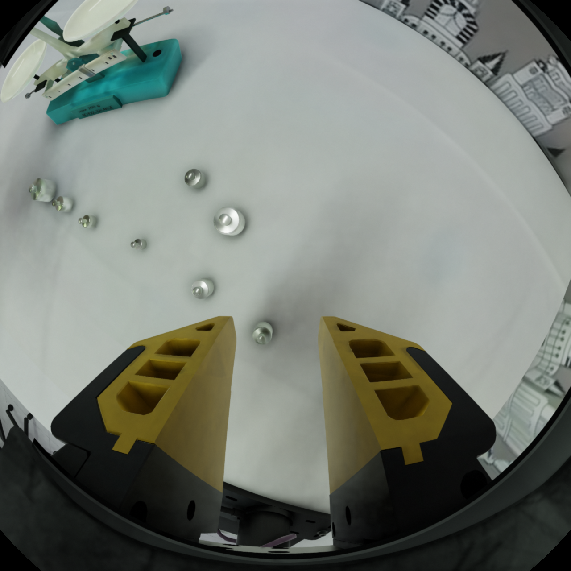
distance camera to the surface at <222, 374>: 79 mm.
range to the surface at <378, 202>: 186 mm.
nearer to lens (the surface at <326, 345> / the silver weight located at <225, 223>): The surface at <326, 345>.
distant one of the surface at <363, 514>, the surface at <63, 190>: The surface at <63, 190>.
the surface at <160, 155> range from camera: 180 mm.
lens-to-surface at <259, 379> distance: 209 mm.
